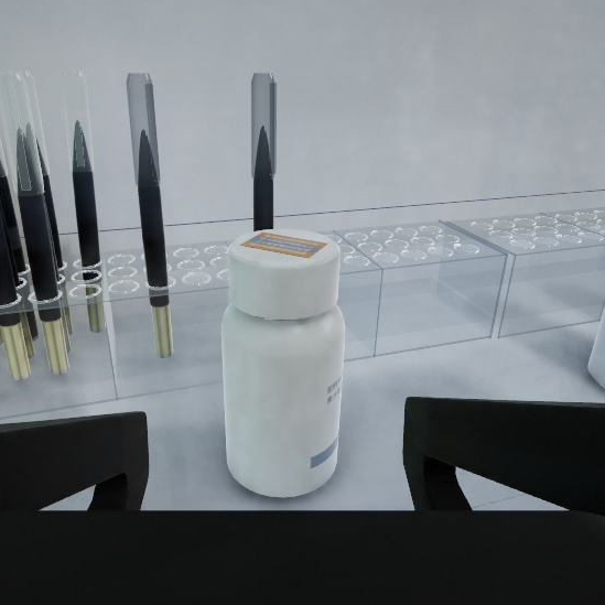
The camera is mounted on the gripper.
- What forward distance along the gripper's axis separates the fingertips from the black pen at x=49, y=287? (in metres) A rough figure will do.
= 0.13
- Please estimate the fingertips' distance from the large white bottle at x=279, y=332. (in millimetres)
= 65
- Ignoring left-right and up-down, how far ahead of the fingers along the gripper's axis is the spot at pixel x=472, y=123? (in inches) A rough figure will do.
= 14
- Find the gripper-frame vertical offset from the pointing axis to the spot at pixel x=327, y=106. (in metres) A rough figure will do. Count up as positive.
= 0.12
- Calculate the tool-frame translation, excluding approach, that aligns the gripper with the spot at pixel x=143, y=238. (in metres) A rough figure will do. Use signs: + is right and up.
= -0.06, 0.03
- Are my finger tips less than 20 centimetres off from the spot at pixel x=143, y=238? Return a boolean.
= True
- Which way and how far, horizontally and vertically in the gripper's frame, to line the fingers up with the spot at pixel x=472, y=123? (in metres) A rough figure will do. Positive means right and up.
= 0.16, 0.11
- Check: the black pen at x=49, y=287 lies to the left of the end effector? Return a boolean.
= True
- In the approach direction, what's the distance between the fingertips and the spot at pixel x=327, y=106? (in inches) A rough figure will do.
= 12
